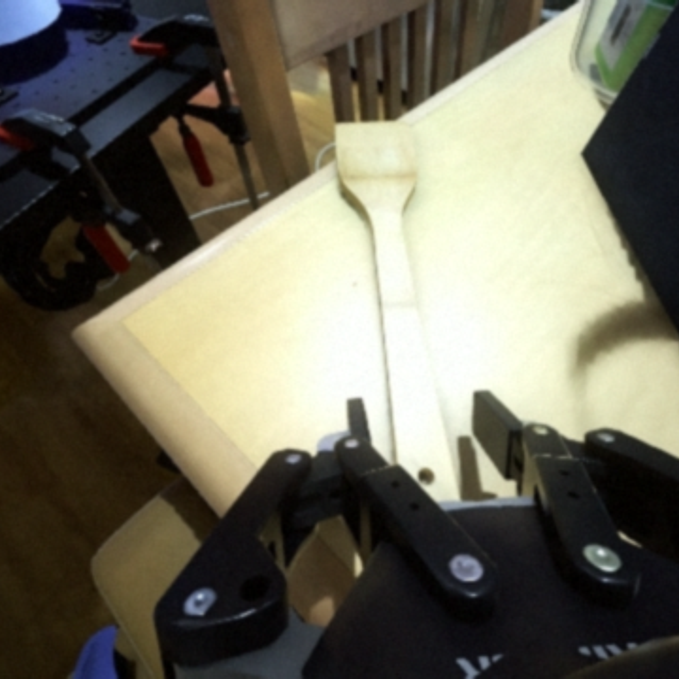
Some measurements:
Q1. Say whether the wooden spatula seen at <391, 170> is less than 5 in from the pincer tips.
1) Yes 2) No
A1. 2

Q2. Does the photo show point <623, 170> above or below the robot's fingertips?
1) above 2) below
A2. 1

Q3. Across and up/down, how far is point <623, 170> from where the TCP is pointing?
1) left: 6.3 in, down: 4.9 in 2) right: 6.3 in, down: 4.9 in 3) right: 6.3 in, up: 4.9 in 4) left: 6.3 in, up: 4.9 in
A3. 3

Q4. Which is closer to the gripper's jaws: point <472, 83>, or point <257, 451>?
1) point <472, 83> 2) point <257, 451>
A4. 2

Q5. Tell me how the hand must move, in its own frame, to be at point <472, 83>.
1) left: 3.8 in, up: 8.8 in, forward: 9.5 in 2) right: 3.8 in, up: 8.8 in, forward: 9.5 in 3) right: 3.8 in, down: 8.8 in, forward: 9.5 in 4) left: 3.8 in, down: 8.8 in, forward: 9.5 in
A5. 2

